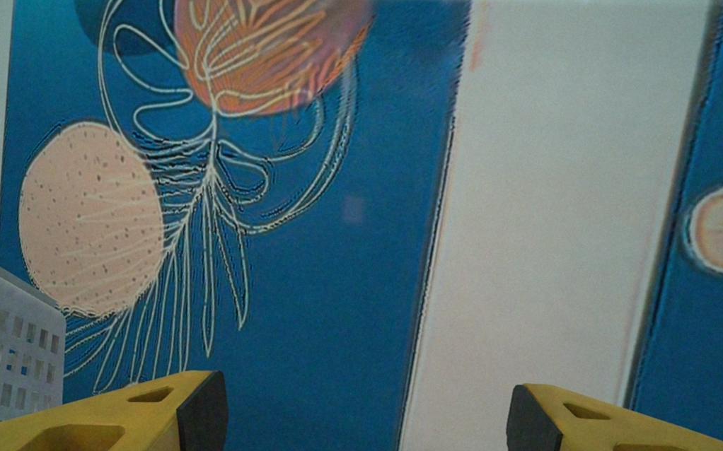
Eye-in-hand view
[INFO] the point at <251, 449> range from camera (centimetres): 41.1
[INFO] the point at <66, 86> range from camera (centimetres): 47.1
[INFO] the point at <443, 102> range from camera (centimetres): 33.9
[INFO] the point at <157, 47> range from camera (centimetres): 42.8
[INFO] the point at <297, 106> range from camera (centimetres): 38.1
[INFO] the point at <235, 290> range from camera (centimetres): 41.0
